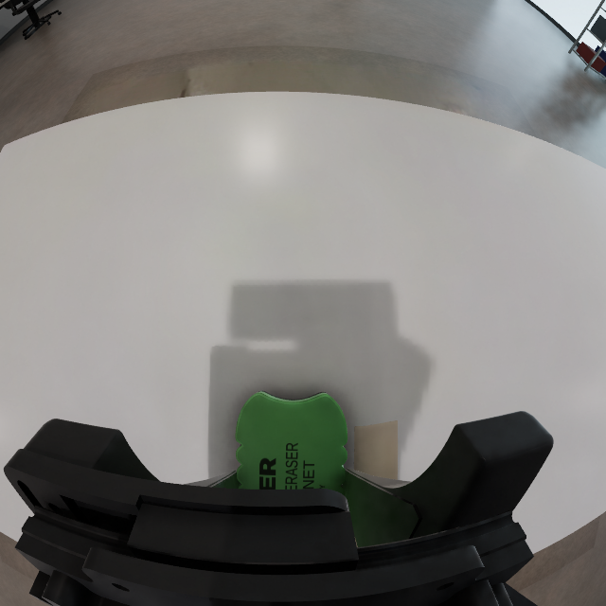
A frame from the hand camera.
point (x=317, y=57) depth estimate ... 134.6cm.
point (x=229, y=81) depth value ... 125.0cm.
measured depth of point (x=222, y=384) ... 16.3cm.
real distance point (x=63, y=325) to point (x=222, y=384) ... 12.1cm.
distance point (x=317, y=57) to point (x=356, y=435) ... 186.5cm.
